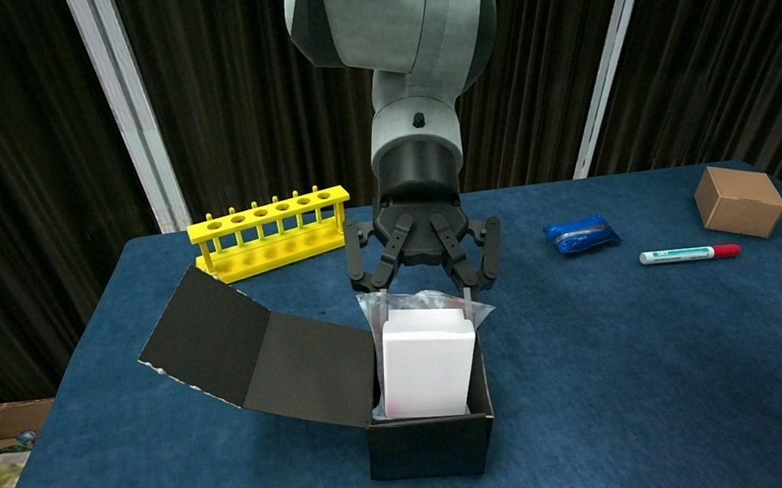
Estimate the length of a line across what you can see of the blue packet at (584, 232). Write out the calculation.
Actual size: about 9.4 cm
Opposite edges: (550, 240), (611, 227)
Size in the image = sqrt((611 - 550)^2 + (240 - 227)^2) = 62 px
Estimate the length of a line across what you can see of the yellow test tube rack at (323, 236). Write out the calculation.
Actual size: about 20.9 cm
Opposite edges: (202, 252), (344, 214)
Size in the image = sqrt((344 - 202)^2 + (252 - 214)^2) = 147 px
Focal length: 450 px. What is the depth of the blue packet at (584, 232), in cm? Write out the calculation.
Distance = focal length * actual size / size in the image = 450 * 9.4 / 62 = 68.2 cm
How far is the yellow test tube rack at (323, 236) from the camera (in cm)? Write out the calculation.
Distance = focal length * actual size / size in the image = 450 * 20.9 / 147 = 64.0 cm
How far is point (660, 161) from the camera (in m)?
1.185
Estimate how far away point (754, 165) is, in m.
1.131
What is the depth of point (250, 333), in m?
0.393
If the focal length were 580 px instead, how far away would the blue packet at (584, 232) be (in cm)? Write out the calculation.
Distance = focal length * actual size / size in the image = 580 * 9.4 / 62 = 87.9 cm
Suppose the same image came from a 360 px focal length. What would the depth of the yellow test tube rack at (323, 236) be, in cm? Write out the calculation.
Distance = focal length * actual size / size in the image = 360 * 20.9 / 147 = 51.2 cm
